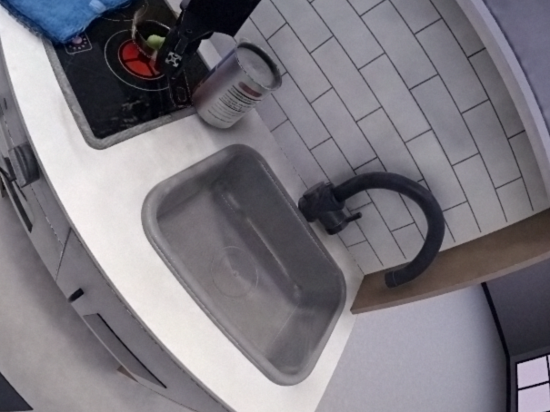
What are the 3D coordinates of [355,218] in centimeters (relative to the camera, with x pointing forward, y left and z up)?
(35.3, -9.9, -1.6)

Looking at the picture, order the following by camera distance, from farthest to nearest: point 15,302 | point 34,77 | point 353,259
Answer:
point 15,302, point 353,259, point 34,77

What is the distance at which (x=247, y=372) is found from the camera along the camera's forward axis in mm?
239

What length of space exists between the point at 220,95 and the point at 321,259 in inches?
9.11

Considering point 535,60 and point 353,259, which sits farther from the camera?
point 353,259

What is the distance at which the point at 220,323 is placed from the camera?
23.6cm

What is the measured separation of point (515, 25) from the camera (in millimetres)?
147

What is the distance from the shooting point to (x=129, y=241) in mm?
213

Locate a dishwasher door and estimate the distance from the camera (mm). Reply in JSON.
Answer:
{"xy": [103, 315], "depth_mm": 313}

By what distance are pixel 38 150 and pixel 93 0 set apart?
0.182 m

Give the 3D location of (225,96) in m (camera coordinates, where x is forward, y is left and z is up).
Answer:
(0.279, 0.051, 0.108)

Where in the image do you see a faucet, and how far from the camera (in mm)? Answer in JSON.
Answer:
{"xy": [415, 268], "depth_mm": 302}

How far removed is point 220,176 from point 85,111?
18.3cm

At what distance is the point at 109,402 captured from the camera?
0.613 meters

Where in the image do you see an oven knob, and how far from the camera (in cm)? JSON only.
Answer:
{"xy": [16, 154], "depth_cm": 19.7}

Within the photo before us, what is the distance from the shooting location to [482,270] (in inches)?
10.27

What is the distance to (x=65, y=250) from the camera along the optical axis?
27.0cm

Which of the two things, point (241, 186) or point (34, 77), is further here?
point (241, 186)

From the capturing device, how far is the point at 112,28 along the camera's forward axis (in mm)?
250

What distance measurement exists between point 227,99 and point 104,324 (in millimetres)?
327
